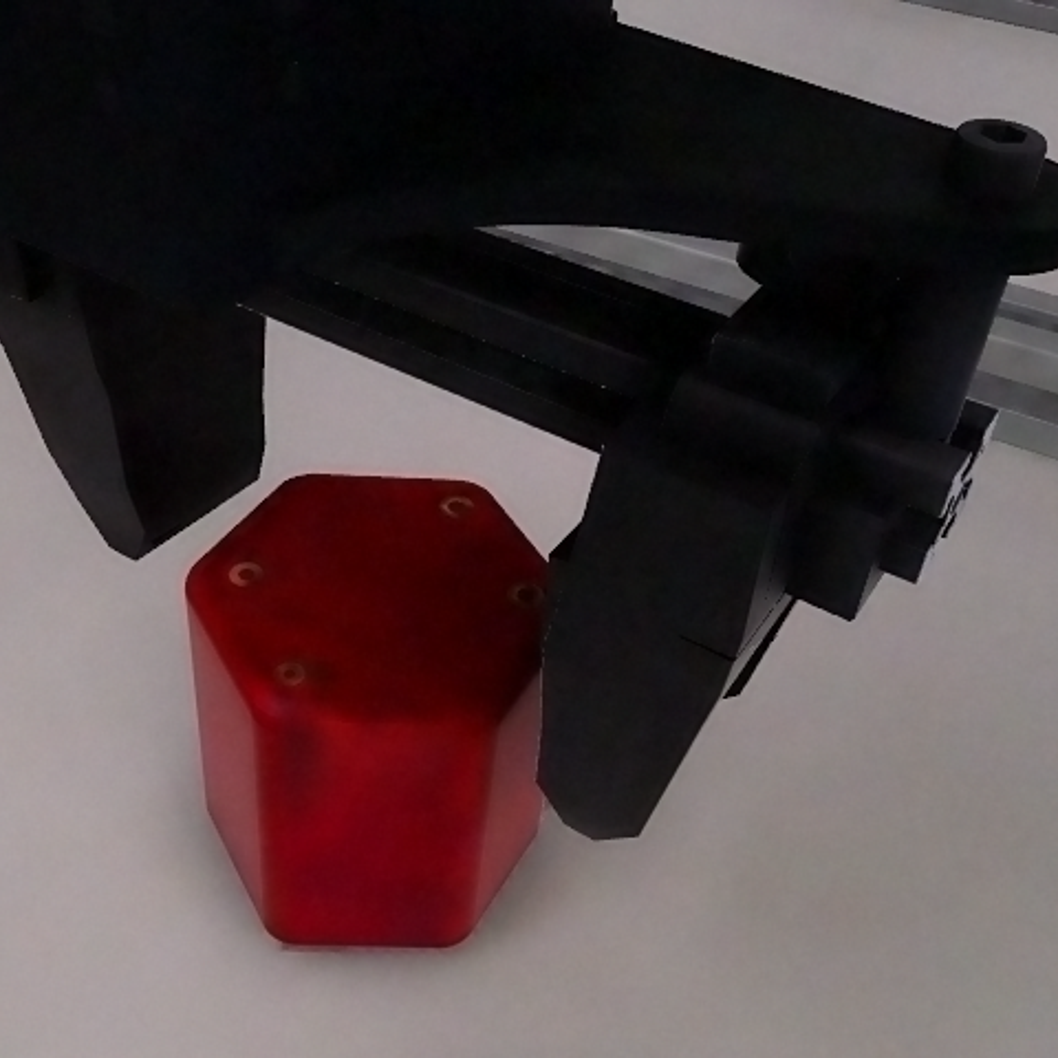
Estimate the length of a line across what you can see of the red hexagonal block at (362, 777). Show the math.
Physical size ≈ 5.4 cm
Endpoints: (360, 947), (368, 476)
Size in pixels = √((368 − 360)² + (947 − 476)²) = 471 px
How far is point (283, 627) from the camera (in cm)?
13.7
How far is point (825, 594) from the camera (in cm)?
9.7
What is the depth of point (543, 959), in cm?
15.7
